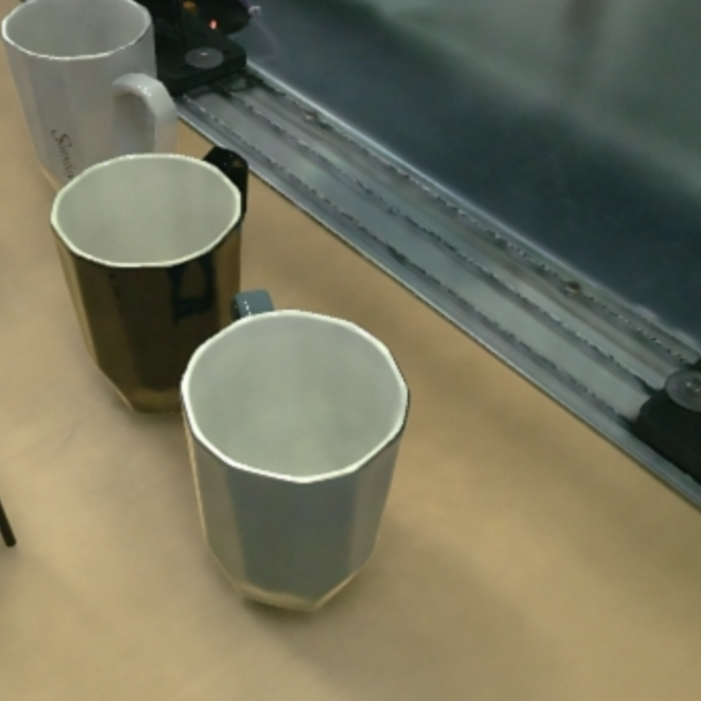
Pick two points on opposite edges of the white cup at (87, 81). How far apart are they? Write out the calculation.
Physical size ≈ 8.1 cm
Opposite edges: (20, 102), (154, 62)
Size in the image = √((154 − 20)² + (102 − 62)²) = 140 px
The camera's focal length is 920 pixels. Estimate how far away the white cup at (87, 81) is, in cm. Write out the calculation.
Distance = focal length × physical size ÷ size in the image = 920 × 8.1 ÷ 140 = 53.2 cm
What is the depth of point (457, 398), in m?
0.485
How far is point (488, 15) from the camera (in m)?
0.792
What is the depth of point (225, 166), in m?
0.446
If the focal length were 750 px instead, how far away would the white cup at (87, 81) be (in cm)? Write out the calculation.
Distance = focal length × physical size ÷ size in the image = 750 × 8.1 ÷ 140 = 43.4 cm
